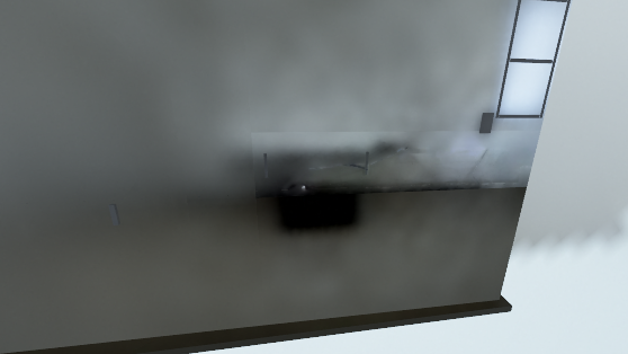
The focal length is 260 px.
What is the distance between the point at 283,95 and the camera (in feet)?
4.15

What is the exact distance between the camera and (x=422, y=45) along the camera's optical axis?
123.7cm

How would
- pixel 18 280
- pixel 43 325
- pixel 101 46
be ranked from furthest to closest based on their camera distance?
1. pixel 43 325
2. pixel 18 280
3. pixel 101 46

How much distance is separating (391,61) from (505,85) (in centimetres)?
66.4

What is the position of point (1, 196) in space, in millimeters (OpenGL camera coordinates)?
(-1443, -90, -1322)

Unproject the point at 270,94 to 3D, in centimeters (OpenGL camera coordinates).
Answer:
(-20.1, 39.7, -126.0)

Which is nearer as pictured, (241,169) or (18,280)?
(241,169)

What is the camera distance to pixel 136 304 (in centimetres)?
156.8

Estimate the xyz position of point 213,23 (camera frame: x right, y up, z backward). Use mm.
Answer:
(-432, 669, -1151)

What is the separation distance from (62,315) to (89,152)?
96.0 cm

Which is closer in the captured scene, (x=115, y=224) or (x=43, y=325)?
(x=115, y=224)

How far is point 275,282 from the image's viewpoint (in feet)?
5.25

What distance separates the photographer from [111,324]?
1.59m

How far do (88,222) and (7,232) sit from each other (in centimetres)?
35.9

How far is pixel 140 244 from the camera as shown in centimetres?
145.2

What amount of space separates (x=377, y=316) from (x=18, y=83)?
2.18 metres

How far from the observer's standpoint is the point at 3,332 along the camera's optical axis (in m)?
1.55

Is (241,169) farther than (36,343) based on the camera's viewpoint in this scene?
No

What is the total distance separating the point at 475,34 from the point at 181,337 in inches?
91.88

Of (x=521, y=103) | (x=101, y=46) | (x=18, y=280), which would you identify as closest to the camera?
(x=101, y=46)

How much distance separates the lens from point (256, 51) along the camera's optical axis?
1197mm

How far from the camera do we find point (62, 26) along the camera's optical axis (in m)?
1.12

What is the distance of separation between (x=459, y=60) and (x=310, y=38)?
0.77 meters
